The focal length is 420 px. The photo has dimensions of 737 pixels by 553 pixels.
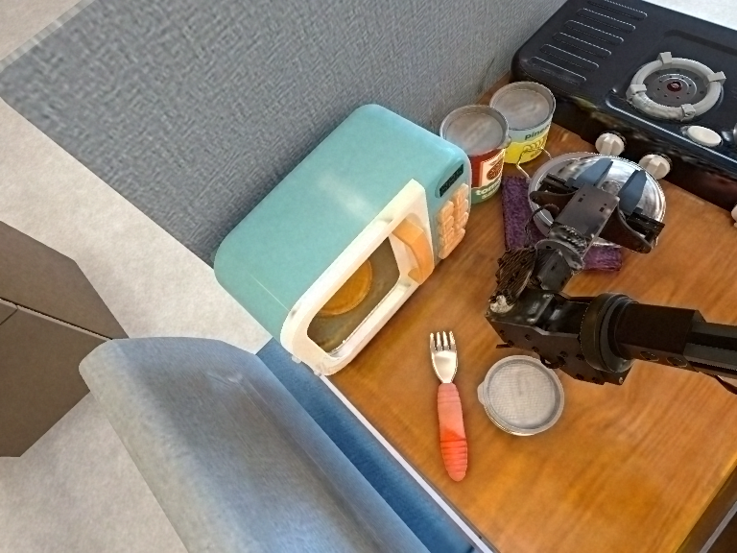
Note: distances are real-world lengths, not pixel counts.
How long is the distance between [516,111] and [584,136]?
0.089m

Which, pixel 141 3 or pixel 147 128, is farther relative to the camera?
pixel 147 128

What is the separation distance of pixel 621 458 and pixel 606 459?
0.011 meters

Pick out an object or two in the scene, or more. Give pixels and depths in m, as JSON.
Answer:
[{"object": "white stove button", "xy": [706, 137], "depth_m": 0.408}, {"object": "fork", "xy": [456, 444], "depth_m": 0.365}, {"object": "stove knob", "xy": [613, 145], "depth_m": 0.449}]

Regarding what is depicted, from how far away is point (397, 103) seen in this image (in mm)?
438

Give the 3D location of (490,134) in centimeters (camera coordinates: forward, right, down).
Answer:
(42.1, 12.2, -14.1)

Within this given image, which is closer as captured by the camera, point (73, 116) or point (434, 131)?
point (73, 116)

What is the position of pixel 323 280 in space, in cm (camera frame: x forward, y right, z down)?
(30.4, -3.2, 0.3)

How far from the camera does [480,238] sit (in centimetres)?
46.1

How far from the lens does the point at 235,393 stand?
459 mm

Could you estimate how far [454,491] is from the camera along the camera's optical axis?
36.8 centimetres

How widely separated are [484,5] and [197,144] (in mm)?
343

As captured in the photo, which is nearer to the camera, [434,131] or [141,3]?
[141,3]

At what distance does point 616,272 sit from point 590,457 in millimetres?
177

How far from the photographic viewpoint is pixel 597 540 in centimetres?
33.5

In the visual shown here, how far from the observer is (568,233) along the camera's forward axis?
307 millimetres

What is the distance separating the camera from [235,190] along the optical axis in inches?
13.78

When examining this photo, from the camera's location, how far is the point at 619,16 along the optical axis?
1.618ft
